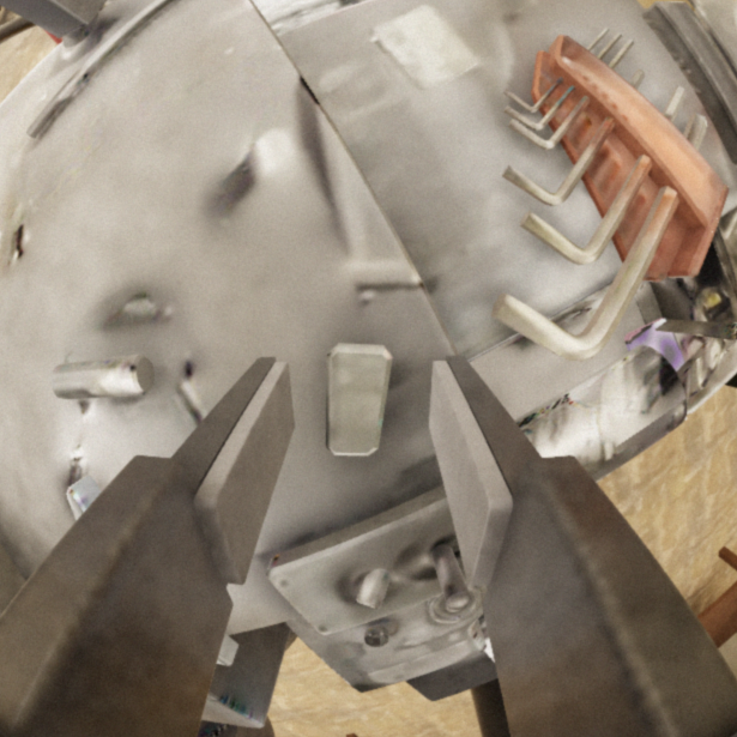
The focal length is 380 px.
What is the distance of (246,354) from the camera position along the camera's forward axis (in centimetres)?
10.7

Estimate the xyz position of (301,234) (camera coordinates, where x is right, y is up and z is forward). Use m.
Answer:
(-0.019, 0.038, 0.102)

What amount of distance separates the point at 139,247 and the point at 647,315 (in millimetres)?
477

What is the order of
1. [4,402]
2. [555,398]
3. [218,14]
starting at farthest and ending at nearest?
[555,398] → [4,402] → [218,14]

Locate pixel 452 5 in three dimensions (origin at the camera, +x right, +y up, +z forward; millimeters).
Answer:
(40, 173, 122)

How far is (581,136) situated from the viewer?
0.412 feet

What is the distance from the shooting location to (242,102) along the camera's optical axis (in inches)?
3.74

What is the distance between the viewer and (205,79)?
9.3 cm

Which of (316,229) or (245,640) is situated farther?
(245,640)

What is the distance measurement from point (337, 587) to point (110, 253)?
0.421ft

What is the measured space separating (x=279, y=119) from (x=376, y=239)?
0.049m

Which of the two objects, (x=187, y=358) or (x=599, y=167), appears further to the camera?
(x=599, y=167)

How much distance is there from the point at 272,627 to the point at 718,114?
390 millimetres

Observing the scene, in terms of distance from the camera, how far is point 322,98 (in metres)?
0.131

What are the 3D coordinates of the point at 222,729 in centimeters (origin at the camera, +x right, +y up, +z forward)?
(-9.2, -22.5, 15.2)

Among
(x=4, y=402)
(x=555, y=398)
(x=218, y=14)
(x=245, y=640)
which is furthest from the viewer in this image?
(x=555, y=398)

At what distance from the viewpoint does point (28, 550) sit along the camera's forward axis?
0.122m

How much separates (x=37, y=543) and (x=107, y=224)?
0.150 metres

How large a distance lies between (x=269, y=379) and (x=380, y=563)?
0.215ft

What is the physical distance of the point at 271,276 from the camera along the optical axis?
104 millimetres

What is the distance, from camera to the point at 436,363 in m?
0.084

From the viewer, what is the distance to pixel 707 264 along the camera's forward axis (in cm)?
25.6

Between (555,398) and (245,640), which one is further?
(555,398)
